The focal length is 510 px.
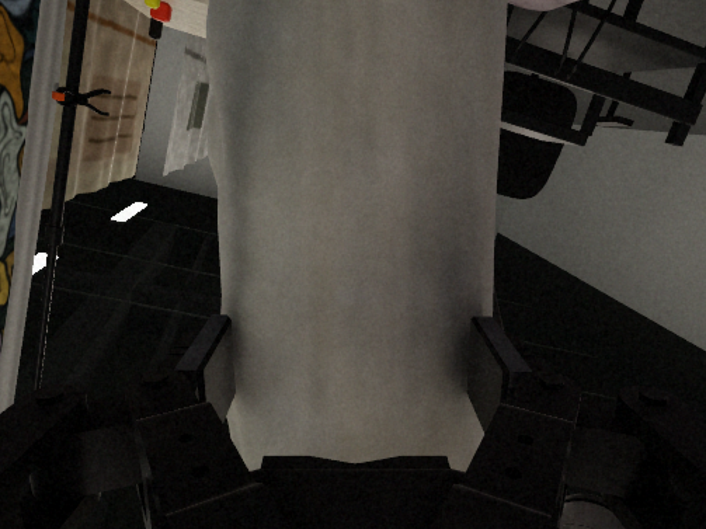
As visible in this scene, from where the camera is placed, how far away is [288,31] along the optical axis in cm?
10.6

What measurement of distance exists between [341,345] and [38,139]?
40.78 inches

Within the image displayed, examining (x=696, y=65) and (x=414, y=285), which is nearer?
(x=414, y=285)

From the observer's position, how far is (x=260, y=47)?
11.2 centimetres

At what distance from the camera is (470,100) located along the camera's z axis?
0.418 ft

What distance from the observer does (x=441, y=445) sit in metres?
0.141

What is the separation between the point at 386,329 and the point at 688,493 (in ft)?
0.211

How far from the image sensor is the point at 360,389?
0.123 metres

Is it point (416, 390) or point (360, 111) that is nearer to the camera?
point (360, 111)

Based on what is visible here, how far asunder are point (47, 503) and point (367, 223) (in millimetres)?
85

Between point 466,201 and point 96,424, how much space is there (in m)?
0.099

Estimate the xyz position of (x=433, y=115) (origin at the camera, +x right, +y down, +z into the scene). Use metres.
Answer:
(0.018, -0.034, 0.117)

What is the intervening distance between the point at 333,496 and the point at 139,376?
54 mm

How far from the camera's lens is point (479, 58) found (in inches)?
5.03

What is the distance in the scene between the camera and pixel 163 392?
0.335 feet

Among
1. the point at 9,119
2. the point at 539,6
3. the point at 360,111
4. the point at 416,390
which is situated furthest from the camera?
the point at 9,119

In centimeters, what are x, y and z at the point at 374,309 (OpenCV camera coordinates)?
(0.5, 1.0, 12.0)

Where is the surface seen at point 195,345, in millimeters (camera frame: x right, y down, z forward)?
(-38, 20, 125)

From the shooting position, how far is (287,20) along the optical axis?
0.347 ft

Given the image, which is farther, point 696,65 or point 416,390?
point 696,65

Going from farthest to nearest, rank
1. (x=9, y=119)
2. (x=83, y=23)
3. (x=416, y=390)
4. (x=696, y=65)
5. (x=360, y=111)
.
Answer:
(x=696, y=65) → (x=83, y=23) → (x=9, y=119) → (x=416, y=390) → (x=360, y=111)

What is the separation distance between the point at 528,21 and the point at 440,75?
118.9 centimetres

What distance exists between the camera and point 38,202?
99.6cm
